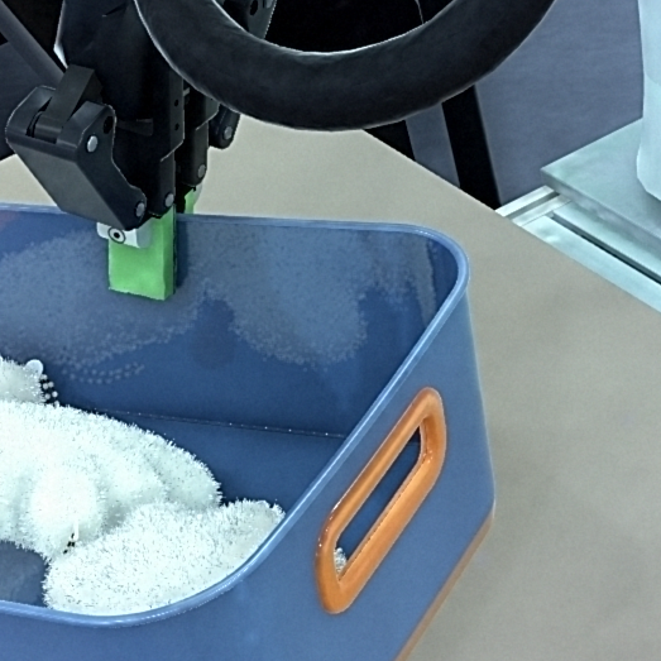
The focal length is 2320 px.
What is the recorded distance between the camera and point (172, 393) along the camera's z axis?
2.753 feet

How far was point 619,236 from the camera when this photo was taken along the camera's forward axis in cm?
141.8

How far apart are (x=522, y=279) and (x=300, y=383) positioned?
13.32 inches

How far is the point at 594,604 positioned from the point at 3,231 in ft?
0.903

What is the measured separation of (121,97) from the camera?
0.739 m

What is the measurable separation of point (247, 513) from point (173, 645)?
0.343 feet

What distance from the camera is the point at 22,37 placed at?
2.517m

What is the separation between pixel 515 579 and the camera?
0.937 metres

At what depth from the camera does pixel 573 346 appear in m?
1.067

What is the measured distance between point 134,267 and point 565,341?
325 millimetres

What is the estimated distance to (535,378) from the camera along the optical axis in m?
1.053

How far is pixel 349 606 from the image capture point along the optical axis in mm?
673

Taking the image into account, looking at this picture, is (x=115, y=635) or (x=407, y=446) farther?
(x=407, y=446)

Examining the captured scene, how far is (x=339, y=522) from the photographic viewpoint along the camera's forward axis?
25.72 inches

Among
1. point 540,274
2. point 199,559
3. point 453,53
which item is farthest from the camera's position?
point 540,274

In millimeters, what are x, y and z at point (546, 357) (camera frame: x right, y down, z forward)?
(99, 12, 1065)

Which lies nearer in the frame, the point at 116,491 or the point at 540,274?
the point at 116,491

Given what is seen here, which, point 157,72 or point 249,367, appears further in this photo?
point 249,367

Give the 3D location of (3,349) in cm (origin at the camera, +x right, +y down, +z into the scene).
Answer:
(-12.3, 0.7, 87.1)

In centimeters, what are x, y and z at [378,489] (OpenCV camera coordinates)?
(1.6, 5.3, 77.8)

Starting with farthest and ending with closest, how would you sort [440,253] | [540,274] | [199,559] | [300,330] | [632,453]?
[540,274]
[632,453]
[300,330]
[440,253]
[199,559]

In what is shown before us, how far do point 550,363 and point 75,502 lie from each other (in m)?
0.377

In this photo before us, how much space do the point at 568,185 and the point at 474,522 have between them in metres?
0.736
